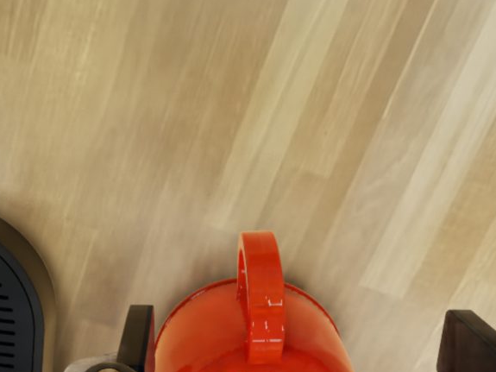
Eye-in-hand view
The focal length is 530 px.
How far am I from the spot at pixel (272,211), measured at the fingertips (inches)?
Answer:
4.9 inches in a straight line.
